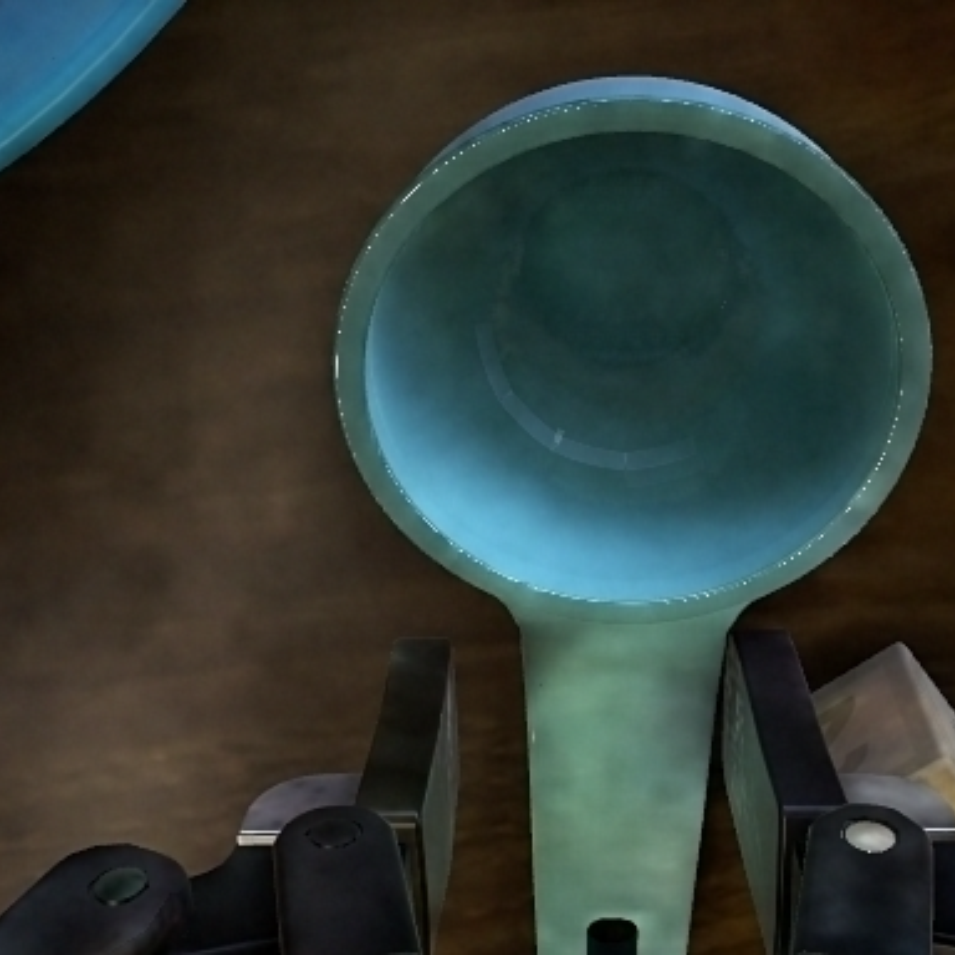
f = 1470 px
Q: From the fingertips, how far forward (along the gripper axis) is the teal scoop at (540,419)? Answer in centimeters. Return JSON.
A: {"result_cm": 1.5}
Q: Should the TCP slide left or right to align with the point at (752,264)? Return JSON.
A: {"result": "right"}
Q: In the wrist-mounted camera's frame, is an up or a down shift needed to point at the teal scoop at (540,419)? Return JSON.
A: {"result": "up"}
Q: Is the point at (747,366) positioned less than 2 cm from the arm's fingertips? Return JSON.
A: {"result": false}
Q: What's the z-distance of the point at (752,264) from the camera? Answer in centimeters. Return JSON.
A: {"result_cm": 18.0}
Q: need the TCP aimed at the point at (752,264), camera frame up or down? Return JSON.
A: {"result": "up"}
